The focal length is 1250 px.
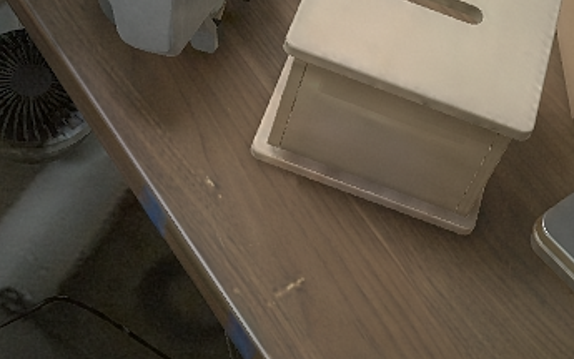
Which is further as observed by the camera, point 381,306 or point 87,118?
point 87,118

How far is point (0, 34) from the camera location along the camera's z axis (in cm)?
183.1

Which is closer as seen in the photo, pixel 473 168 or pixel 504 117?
pixel 504 117

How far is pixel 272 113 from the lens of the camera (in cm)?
80.3

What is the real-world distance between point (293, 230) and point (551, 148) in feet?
0.660

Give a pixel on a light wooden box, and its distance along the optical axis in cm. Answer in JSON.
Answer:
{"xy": [365, 88], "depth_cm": 72.5}

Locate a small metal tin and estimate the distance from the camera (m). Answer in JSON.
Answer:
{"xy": [536, 248], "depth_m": 0.791}

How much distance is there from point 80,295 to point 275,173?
0.962m

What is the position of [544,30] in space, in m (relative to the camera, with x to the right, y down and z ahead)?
(0.156, -0.090, 0.752)

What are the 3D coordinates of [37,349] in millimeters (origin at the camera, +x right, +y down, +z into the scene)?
(-323, 221, 1639)

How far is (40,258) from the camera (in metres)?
1.718

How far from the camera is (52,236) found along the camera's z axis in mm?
1741

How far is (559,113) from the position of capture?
870 mm

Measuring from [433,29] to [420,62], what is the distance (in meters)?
0.029

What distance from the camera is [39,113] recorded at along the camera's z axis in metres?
1.750

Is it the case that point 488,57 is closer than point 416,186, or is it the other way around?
point 488,57

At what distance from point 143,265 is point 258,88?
95.3cm

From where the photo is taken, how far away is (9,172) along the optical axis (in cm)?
178.8

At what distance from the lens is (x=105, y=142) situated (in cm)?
79.7
